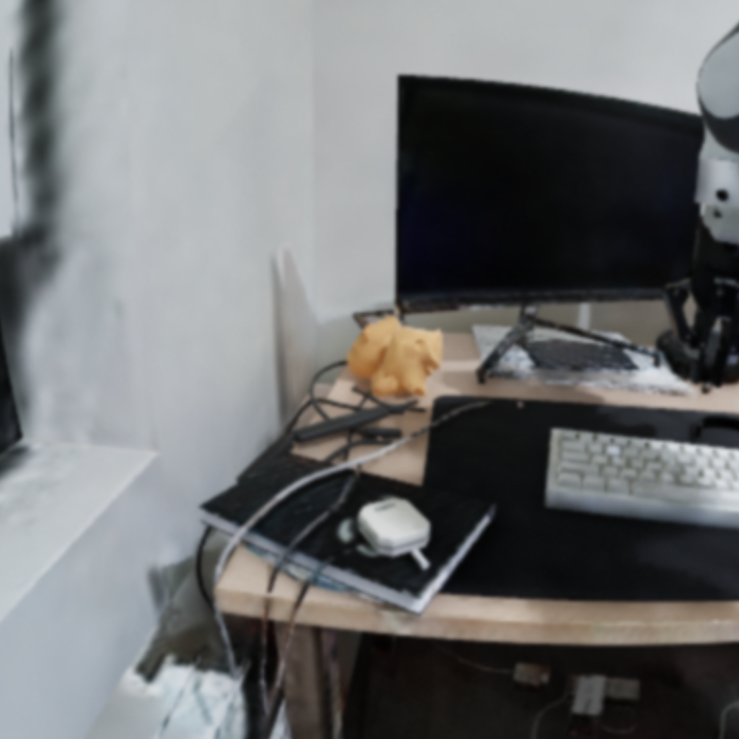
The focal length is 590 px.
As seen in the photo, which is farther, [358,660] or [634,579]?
[358,660]

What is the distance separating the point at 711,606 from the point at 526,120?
638 mm

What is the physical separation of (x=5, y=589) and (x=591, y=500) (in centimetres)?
49.7

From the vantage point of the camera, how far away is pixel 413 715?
109.9 centimetres

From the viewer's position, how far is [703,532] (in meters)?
0.466

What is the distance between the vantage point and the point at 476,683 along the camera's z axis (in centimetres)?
118.2

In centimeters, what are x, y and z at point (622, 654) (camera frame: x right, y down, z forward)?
(61.6, 68.2, 122.9)

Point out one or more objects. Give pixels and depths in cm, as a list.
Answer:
- monitor (549, 179): 78.1 cm
- white keyboard (612, 463): 54.4 cm

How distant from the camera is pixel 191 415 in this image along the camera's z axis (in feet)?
2.154

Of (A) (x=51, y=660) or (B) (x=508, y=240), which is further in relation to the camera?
(B) (x=508, y=240)

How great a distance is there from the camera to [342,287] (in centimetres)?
121.3

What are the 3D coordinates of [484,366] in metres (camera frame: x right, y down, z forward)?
(0.164, -0.005, 0.837)

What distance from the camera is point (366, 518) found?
1.439 ft

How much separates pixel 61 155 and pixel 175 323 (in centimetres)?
21.5

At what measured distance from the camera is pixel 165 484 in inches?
23.34

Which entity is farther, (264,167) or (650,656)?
(650,656)

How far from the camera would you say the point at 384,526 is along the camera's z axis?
42.7 cm

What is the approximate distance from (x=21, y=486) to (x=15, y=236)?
0.254 metres
